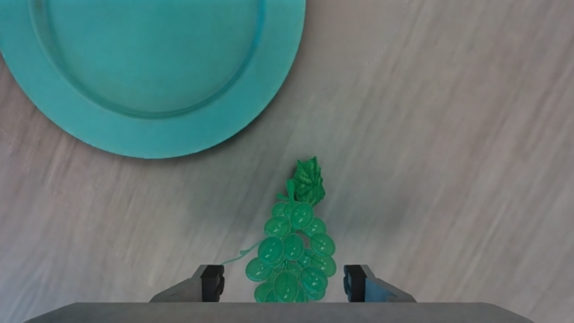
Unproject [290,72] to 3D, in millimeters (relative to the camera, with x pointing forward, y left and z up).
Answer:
(191, -3, 75)

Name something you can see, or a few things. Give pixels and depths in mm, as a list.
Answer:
- green grapes (313, 262): 169 mm

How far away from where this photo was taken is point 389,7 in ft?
0.609

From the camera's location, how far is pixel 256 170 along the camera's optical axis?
19.8cm

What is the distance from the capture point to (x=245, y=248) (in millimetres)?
204

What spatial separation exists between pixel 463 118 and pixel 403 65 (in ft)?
0.225

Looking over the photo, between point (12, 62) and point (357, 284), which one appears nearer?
point (357, 284)

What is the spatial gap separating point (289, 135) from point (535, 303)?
27.0 centimetres

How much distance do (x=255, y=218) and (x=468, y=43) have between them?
0.764 feet

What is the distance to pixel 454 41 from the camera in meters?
0.187

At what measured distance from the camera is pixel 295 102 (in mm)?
193

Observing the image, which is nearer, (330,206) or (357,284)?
(357,284)

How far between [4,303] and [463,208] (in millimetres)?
430

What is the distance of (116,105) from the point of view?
18.8 centimetres

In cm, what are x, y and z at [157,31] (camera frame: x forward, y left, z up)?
(18.2, 10.4, 10.5)

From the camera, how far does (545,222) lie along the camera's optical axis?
19.9 centimetres

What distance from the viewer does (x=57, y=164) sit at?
0.200 meters
